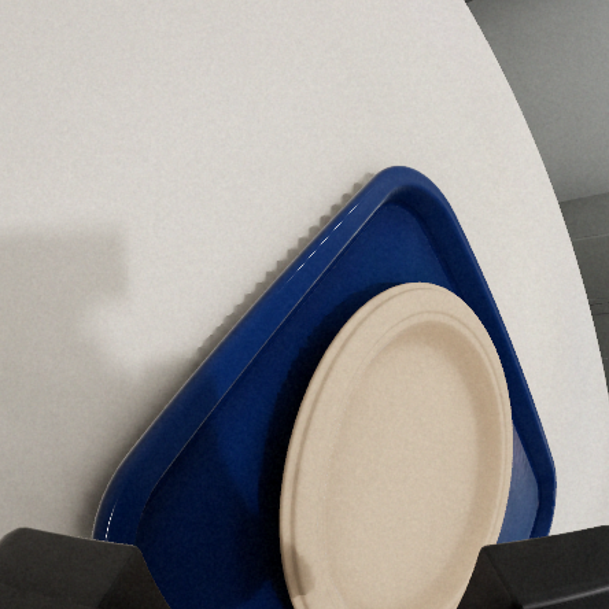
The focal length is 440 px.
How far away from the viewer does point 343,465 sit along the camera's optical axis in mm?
199

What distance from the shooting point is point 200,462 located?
15.5 centimetres

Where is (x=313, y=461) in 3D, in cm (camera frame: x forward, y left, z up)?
(16.3, -0.3, -6.1)

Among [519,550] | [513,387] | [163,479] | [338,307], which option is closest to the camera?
[519,550]

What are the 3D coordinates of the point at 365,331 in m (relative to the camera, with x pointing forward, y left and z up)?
(0.192, -0.027, -0.012)

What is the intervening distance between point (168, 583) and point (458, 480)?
8.21 inches

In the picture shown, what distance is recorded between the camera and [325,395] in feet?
0.56

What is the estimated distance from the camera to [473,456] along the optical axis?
0.29 meters

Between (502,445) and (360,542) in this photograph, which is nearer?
(360,542)

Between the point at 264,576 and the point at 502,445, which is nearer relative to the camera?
the point at 264,576

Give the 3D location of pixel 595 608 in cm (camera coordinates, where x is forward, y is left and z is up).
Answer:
(3.0, -3.0, -3.1)

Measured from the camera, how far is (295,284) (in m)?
0.18

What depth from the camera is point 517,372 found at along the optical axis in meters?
0.33

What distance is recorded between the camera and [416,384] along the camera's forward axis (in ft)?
0.81

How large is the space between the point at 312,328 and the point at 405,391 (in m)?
0.07

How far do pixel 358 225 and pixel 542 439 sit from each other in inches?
12.10

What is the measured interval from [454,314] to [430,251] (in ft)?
0.18

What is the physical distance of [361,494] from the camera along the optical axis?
0.20 meters

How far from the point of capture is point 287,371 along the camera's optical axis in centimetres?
19.0

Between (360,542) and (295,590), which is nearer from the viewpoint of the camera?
(295,590)

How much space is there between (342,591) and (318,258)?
0.533 ft

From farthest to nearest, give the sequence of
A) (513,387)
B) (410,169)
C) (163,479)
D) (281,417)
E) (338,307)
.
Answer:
(513,387) > (410,169) > (338,307) > (281,417) > (163,479)

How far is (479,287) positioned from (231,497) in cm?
22.8
